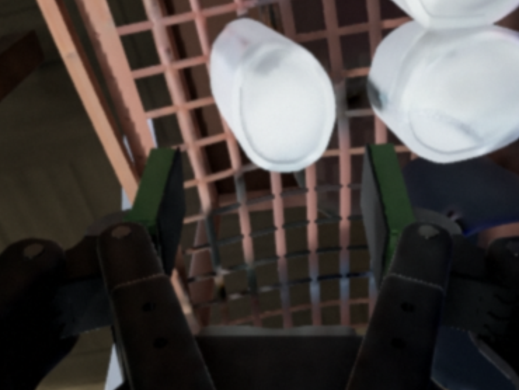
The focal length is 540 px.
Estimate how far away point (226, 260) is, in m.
0.697
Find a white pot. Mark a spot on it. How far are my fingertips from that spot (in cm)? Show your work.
Where the fingertips would meet: pixel (271, 175), depth ≈ 17.4 cm
White pot: pixel (268, 90), depth ≈ 20.9 cm
Ahead = object depth - fingertip depth = 20.9 - 17.4 = 3.5 cm
Right of the fingertips ≈ 0.0 cm
Down from the fingertips ≈ -2.9 cm
Distance = √(ahead² + right² + down²) = √(3.5² + 0.0² + (-2.9)²) = 4.5 cm
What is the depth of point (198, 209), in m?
0.663
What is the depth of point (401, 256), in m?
0.117
